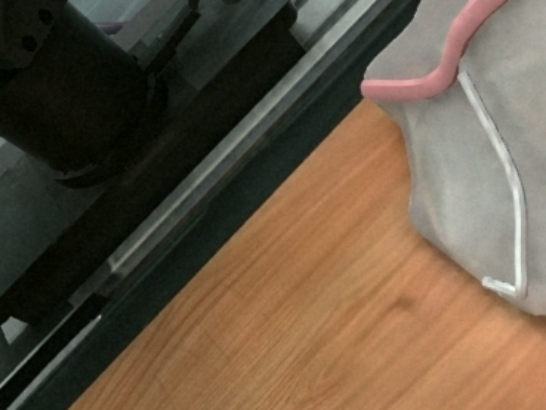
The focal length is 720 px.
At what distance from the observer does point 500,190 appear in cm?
22.4

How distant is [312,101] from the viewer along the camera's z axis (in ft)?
1.125

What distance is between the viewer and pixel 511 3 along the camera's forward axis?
0.667 ft

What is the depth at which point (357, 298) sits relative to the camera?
262 mm

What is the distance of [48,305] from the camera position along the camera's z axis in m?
0.355

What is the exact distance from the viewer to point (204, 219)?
0.344 metres

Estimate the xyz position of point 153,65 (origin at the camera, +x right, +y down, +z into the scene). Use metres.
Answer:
(-0.051, -0.063, 0.341)

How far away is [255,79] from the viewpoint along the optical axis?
0.347 m

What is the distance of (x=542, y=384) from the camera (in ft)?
0.681

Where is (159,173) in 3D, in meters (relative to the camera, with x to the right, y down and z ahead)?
(-0.050, -0.015, 0.348)

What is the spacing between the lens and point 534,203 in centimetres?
21.1
